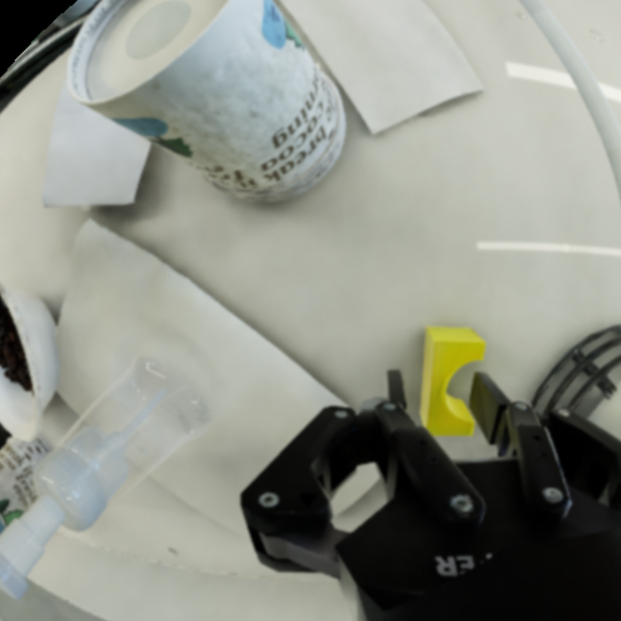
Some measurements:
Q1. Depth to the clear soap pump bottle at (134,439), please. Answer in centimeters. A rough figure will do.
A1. about 16 centimeters

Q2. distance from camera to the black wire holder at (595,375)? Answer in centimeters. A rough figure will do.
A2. about 15 centimeters

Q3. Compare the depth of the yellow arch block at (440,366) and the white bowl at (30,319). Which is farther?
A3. the white bowl

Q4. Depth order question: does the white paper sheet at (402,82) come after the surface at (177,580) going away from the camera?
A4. no

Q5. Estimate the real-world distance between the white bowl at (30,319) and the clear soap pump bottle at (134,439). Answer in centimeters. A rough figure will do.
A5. about 17 centimeters

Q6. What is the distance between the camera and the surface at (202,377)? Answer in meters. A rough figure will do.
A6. about 0.23 meters

